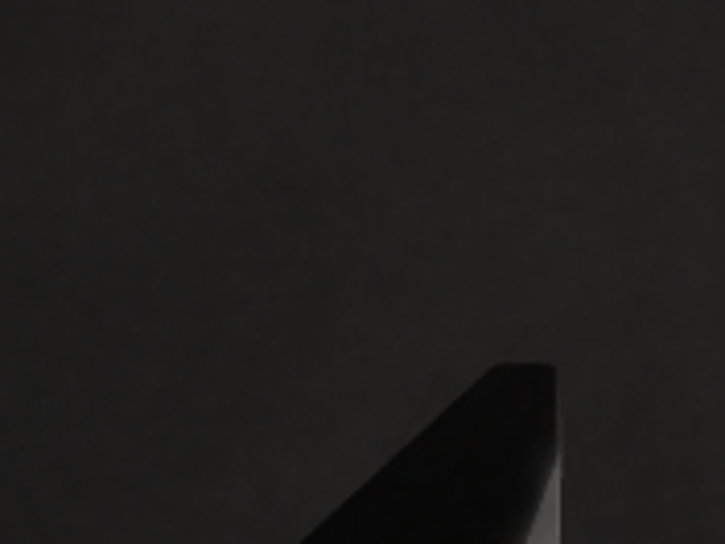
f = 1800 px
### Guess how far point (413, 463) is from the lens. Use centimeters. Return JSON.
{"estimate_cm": 9.3}

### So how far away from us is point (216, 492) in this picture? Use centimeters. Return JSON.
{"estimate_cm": 31.4}

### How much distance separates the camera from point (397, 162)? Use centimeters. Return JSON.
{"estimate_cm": 33.0}

